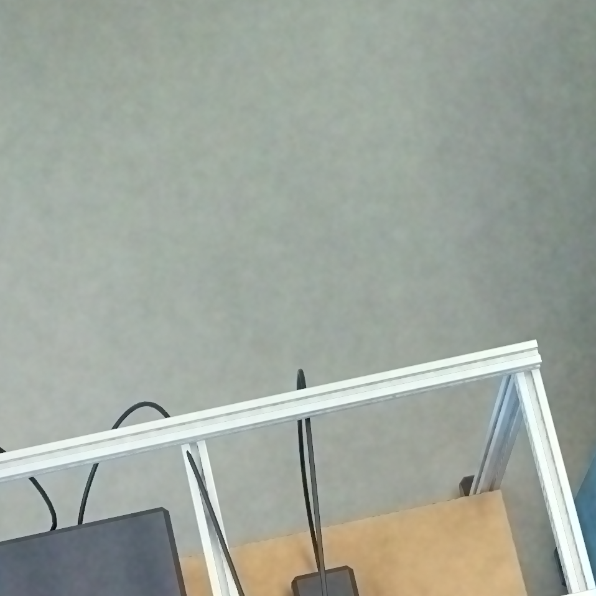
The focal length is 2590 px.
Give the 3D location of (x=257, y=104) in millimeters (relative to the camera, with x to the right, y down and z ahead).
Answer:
(-44, -210, 2818)

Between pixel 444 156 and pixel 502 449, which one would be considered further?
pixel 444 156

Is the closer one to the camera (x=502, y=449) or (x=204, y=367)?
(x=502, y=449)

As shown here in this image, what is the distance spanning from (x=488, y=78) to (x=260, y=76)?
0.25 meters

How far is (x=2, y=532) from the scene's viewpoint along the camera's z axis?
267.2 cm

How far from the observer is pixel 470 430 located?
2707 millimetres

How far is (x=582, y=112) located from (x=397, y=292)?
28.9 cm

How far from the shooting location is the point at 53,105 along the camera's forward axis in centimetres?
281.6

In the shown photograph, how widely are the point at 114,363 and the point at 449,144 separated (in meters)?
0.43

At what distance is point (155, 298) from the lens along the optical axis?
9.021 ft

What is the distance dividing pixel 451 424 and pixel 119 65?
0.54m

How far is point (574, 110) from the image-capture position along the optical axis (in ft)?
9.24

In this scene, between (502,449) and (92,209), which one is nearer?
(502,449)

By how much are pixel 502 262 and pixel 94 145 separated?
1.503 ft

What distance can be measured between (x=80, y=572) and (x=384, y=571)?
380 mm

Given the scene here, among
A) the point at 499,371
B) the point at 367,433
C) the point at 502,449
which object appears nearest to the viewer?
the point at 499,371

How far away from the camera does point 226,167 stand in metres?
2.79

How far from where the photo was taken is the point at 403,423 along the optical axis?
270.9 cm

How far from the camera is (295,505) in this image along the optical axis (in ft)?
8.80

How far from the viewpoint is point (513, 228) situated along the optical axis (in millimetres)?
2776

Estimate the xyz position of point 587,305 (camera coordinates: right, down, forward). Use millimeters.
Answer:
(307, 8, 2749)

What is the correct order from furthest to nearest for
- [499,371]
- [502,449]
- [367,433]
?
1. [367,433]
2. [502,449]
3. [499,371]

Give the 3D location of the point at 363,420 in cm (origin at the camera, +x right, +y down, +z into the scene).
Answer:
(6.9, 12.8, 271.0)
